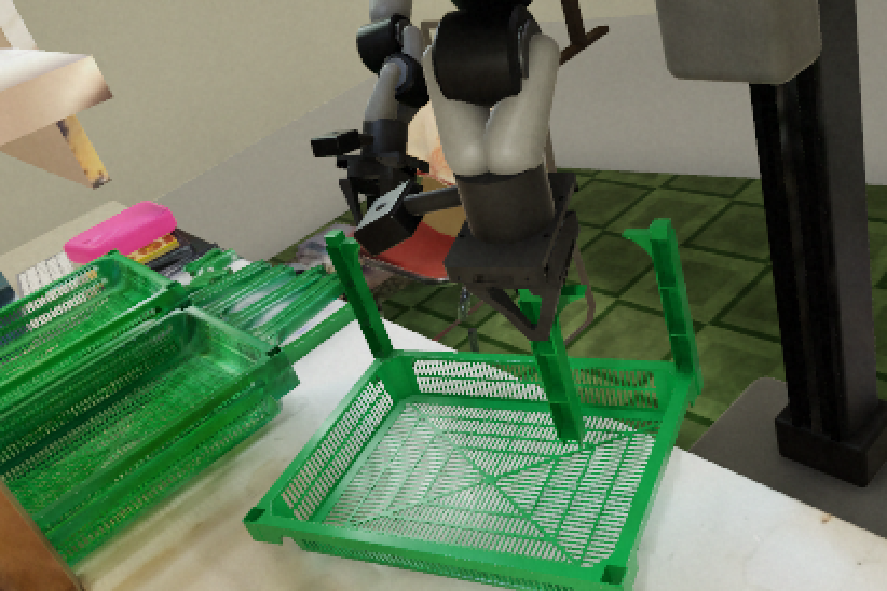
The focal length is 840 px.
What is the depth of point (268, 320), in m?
1.185
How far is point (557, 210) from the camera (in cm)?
54.0
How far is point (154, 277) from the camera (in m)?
1.196
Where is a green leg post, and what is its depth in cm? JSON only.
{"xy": [568, 397], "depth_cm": 63.7}
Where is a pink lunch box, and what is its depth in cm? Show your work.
Position in the image: (134, 225)
Edges: (72, 260), (169, 209)
Apparent span = √((169 - 72)² + (260 - 209)²) = 110 px
True span ≈ 18.3 cm
Depth = focal length × true span / apparent span = 840 × 18.3 / 110 = 139.7 cm
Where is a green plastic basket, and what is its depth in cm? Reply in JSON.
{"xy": [367, 544], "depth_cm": 72.0}
